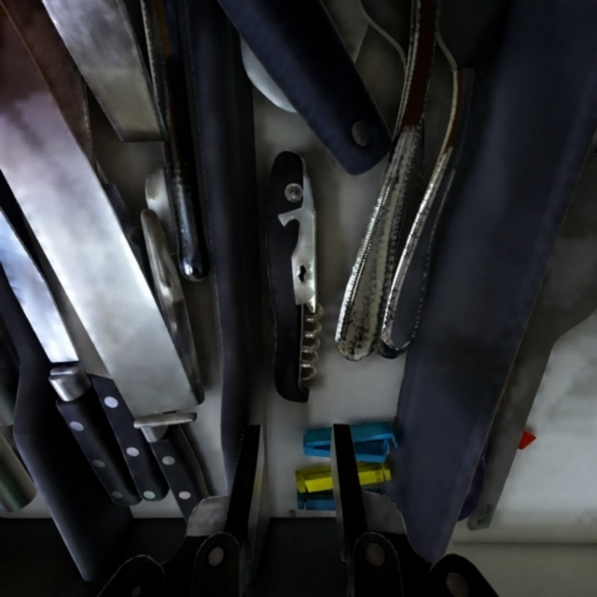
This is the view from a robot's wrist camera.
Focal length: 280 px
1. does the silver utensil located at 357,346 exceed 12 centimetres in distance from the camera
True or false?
True
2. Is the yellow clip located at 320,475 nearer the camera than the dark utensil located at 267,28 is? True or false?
False
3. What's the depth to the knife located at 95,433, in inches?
6.3 inches
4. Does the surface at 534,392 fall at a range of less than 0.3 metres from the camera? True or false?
True
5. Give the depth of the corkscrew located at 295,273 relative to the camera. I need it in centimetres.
12.9 centimetres
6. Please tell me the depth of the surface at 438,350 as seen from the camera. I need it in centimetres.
13.9 centimetres
